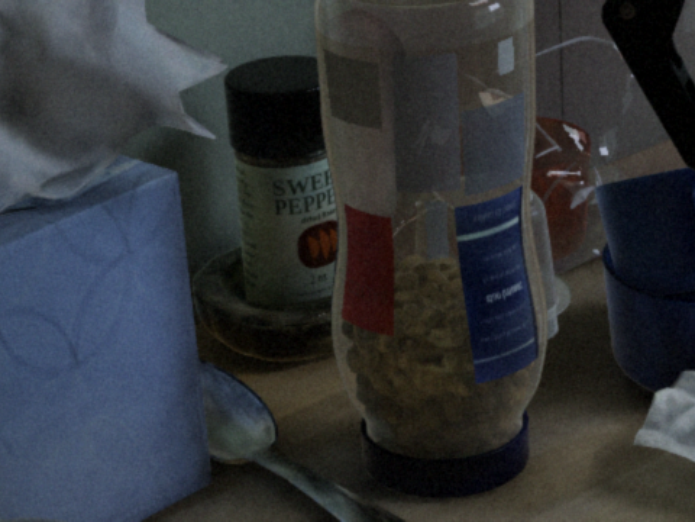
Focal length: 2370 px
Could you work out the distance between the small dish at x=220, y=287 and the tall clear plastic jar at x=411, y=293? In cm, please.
My estimate is 18.7 centimetres.
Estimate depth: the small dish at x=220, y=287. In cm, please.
About 103.7 centimetres from the camera.
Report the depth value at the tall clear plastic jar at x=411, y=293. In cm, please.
The depth is 86.8 centimetres.
